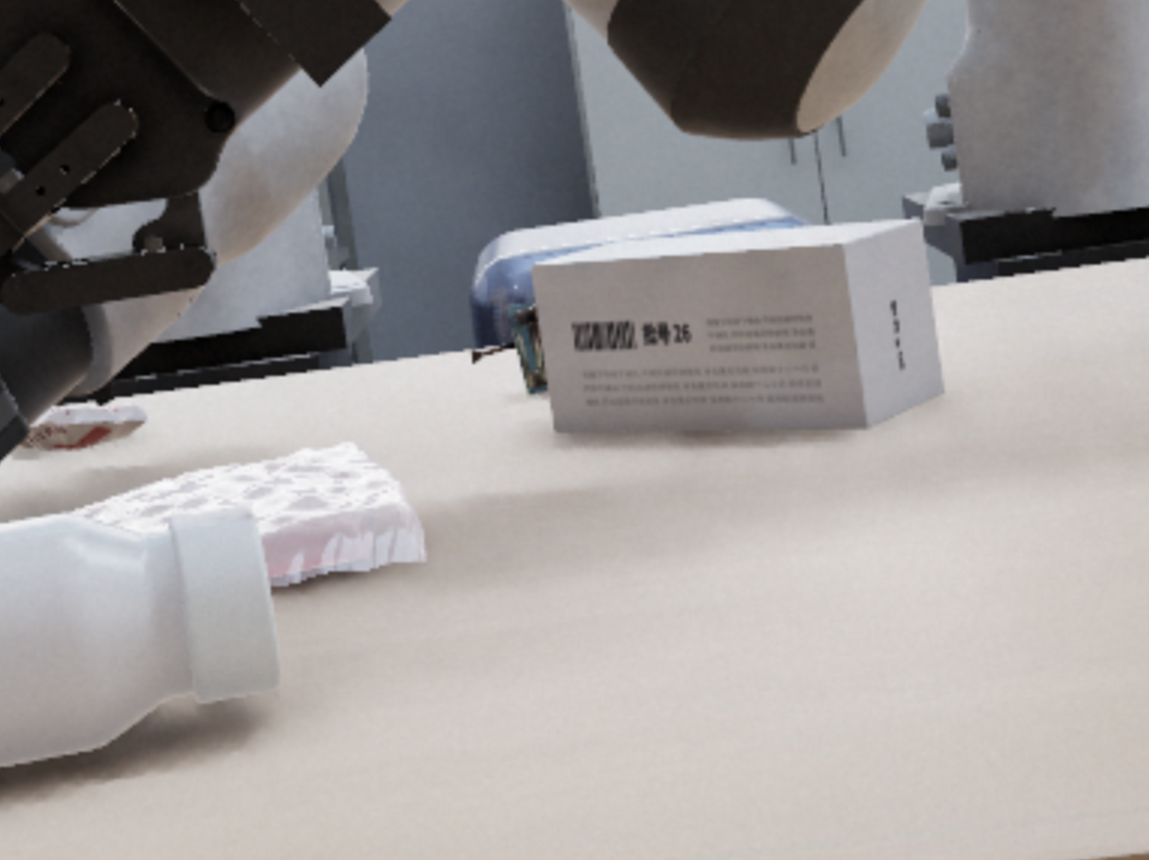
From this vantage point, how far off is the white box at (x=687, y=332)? about 0.748 m
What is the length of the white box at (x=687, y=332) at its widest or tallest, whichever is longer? about 0.141 m
